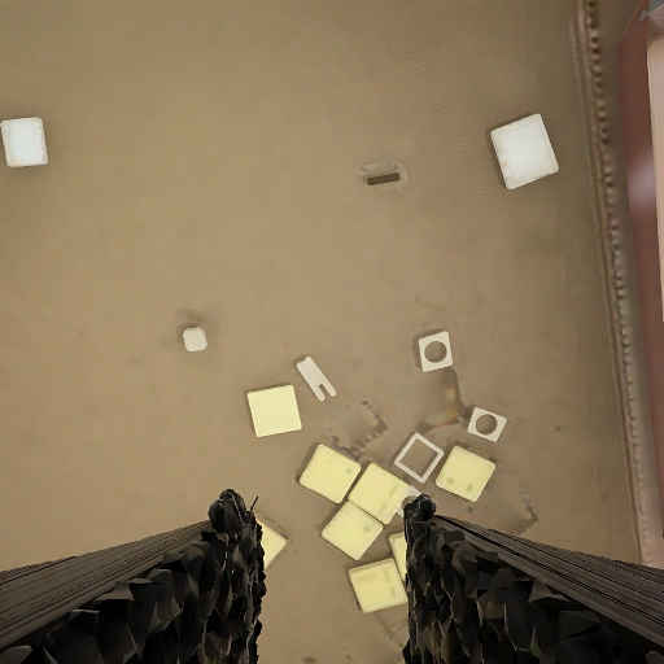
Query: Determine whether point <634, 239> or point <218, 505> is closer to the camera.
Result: point <218, 505>
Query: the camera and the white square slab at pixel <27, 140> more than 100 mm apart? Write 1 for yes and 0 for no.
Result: 1
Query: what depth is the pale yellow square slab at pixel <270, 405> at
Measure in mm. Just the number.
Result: 193
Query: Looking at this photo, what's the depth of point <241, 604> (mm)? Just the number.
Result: 72
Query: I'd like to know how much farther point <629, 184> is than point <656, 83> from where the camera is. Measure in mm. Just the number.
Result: 27
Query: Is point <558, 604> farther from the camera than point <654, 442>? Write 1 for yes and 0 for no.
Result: 0
